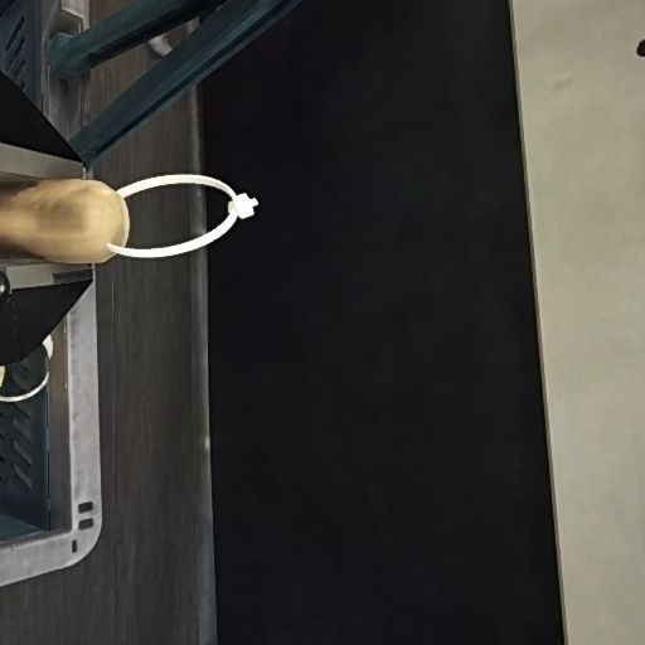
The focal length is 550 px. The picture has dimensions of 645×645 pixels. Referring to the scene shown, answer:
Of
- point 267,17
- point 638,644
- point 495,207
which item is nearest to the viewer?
point 267,17

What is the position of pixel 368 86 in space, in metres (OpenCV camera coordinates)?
(0.027, -0.140, 0.325)

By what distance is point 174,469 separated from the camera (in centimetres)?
37.9

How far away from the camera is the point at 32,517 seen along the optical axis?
194 mm

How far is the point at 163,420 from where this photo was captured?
0.376m

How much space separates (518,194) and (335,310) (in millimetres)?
122

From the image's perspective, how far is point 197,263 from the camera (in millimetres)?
410

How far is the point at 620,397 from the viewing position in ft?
0.556

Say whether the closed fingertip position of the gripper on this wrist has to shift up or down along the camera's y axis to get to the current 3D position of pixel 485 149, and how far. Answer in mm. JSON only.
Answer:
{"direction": "up", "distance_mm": 58}

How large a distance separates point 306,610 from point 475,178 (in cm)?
27.0

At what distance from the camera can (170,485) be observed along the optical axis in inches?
14.77

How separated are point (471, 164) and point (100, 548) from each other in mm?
308

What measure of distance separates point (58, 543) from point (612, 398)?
17.7 centimetres

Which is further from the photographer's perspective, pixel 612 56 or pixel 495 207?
pixel 495 207

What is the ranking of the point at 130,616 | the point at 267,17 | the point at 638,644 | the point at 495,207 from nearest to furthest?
1. the point at 267,17
2. the point at 638,644
3. the point at 495,207
4. the point at 130,616

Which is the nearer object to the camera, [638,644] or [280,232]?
[638,644]

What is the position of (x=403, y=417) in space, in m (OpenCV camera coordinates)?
(0.044, 0.051, 0.296)

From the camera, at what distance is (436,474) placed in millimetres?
282

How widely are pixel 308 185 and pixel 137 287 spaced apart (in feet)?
0.437

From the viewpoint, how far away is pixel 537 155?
0.188 meters

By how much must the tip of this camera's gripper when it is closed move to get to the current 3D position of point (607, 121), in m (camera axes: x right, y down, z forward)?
(0.171, -0.035, 0.017)

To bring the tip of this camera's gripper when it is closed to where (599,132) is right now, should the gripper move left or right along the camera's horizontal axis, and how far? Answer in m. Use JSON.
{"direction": "right", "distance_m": 0.169}

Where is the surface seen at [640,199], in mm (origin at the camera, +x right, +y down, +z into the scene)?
(97, -37, 167)

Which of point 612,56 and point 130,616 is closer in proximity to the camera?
point 612,56

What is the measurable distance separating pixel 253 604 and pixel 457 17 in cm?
37.6

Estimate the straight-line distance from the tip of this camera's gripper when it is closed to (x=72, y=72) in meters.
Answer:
0.068

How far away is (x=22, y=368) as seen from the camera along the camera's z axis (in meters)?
0.202
